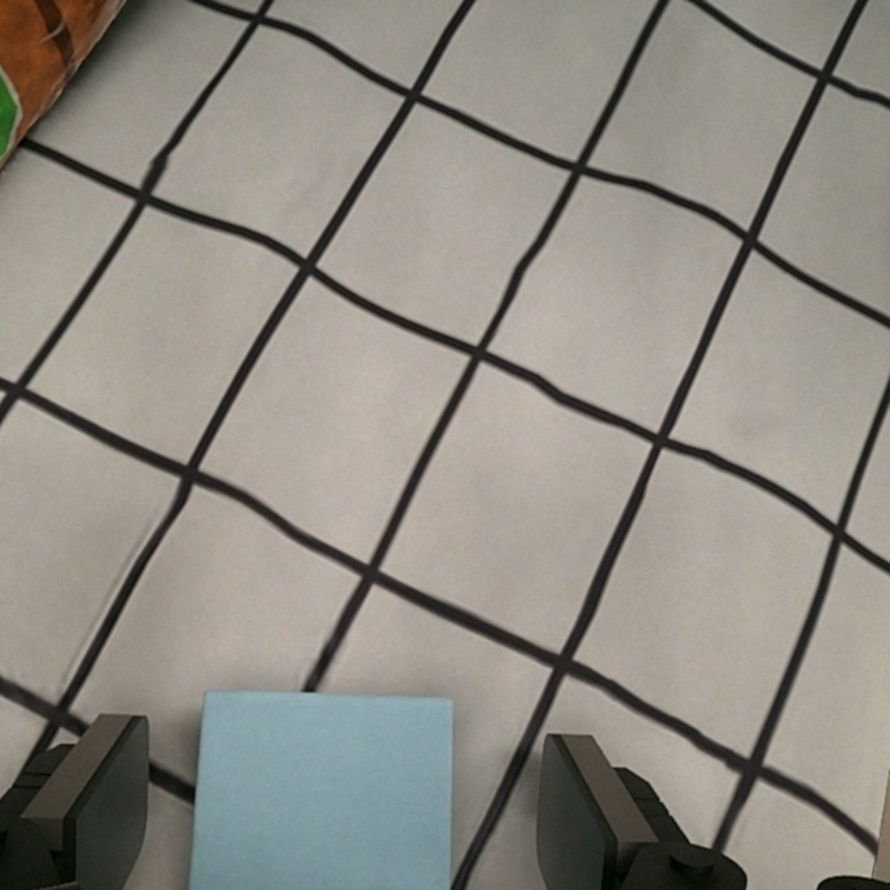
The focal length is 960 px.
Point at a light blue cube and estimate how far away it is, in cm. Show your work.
Position in the image: (319, 798)
Edges: (193, 820), (450, 827)
Size in pixels = √((450 - 193)² + (827 - 820)²) = 257 px
True size ≈ 3.6 cm
Depth = focal length · true size / size in pixels = 960 · 3.6 / 257 = 13.4 cm
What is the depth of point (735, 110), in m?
0.204
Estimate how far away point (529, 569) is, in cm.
17.3
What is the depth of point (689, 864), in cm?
10.5
